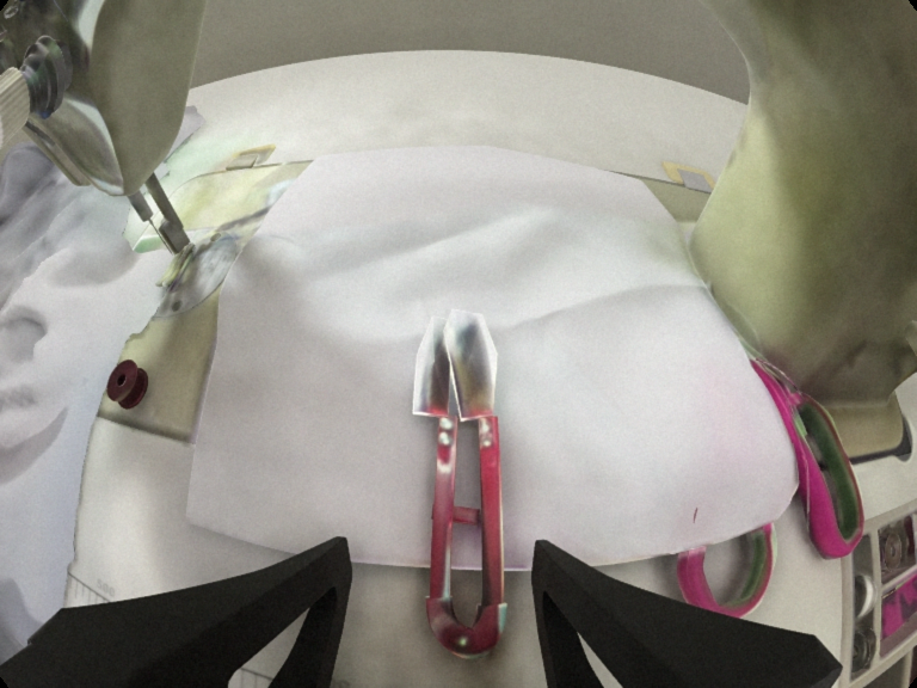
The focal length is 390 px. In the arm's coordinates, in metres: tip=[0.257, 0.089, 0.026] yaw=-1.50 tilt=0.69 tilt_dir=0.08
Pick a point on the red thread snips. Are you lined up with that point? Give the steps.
Red thread snips: at (462, 358)
Where the gripper would land if lowered vertically: (441, 560)
Error right in the image: about 0.005 m
Error up in the image: about 0.063 m
Image right, in the arm's axes = (cos(yaw), sin(yaw)) = (cos(-1.50), sin(-1.50)) = (0.071, -0.997)
Image up, in the arm's axes = (-sin(yaw), cos(yaw)) = (0.997, 0.071)
Move = error right * image right + error up * image up = 0.005 * (0.071, -0.997) + 0.063 * (0.997, 0.071) = (0.063, -0.001) m
Target = tip + move = (0.257, 0.089) + (0.063, -0.001) = (0.320, 0.088) m
Length of the move = sqrt(0.063^2 + (-0.001)^2) = 0.063 m
Lined up (within 0.02 m)? 0.063 >= 0.02, so no
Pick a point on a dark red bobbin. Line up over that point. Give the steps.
Dark red bobbin: at (125, 382)
Where the gripper would land if lowered vertically: (441, 560)
Error right in the image: about -0.139 m
Error up in the image: about 0.050 m
Image right, in the arm's axes = (cos(yaw), sin(yaw)) = (cos(-1.50), sin(-1.50)) = (0.071, -0.997)
Image up, in the arm's axes = (-sin(yaw), cos(yaw)) = (0.997, 0.071)
Move = error right * image right + error up * image up = -0.139 * (0.071, -0.997) + 0.050 * (0.997, 0.071) = (0.040, 0.142) m
Target = tip + move = (0.257, 0.089) + (0.040, 0.142) = (0.297, 0.231) m
Length of the move = sqrt(0.040^2 + 0.142^2) = 0.148 m
Lined up already (within 0.02 m)? 0.148 >= 0.02, so no
